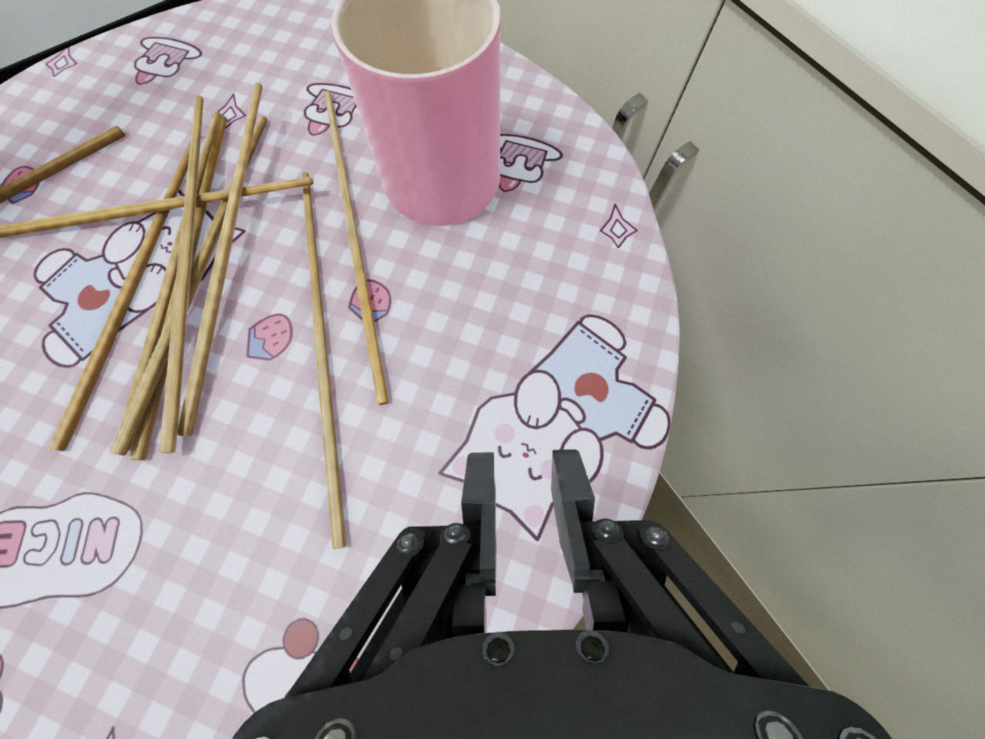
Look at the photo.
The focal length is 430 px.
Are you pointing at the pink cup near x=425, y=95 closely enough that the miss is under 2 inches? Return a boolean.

false

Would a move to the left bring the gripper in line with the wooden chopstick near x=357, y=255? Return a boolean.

true

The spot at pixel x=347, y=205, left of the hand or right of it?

left

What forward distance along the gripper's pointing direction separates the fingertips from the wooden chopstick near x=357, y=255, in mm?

roughly 197 millimeters

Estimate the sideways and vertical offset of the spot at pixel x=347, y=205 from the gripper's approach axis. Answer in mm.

left 111 millimeters, then up 44 millimeters

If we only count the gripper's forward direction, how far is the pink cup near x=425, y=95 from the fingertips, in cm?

roughly 15.1 centimeters

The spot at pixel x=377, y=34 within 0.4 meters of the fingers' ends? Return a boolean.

true

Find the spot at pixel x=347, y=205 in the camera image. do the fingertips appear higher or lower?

lower

